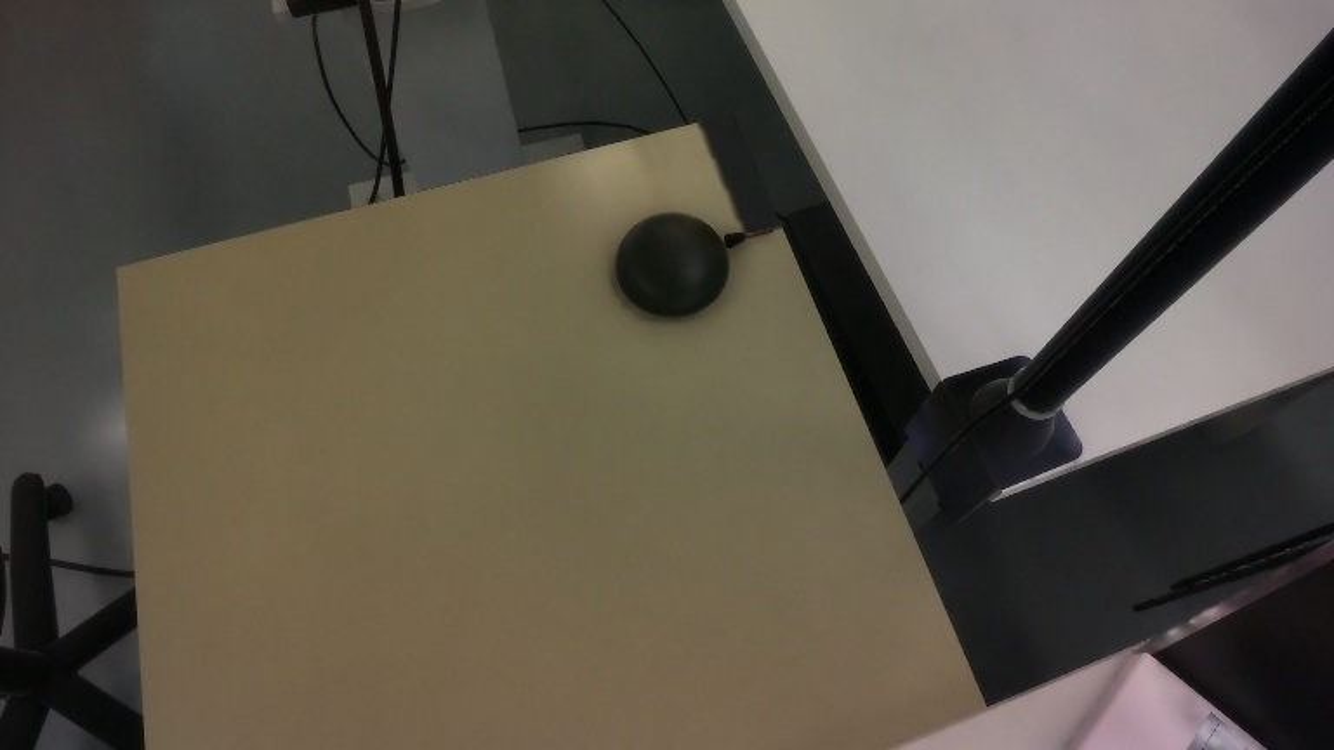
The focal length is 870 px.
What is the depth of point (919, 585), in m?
0.565
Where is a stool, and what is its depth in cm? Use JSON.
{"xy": [54, 686], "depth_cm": 108.0}
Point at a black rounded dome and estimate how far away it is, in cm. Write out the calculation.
Pixel: (664, 275)
Endpoints: (681, 317), (698, 217)
Size in pixels = sqrt((698 - 681)**2 + (317 - 217)**2) = 101 px
True size ~ 8.0 cm
Depth = focal length * true size / size in pixels = 870 * 8.0 / 101 = 68.9 cm
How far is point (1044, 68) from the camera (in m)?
0.663
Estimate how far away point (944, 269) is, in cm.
59.2
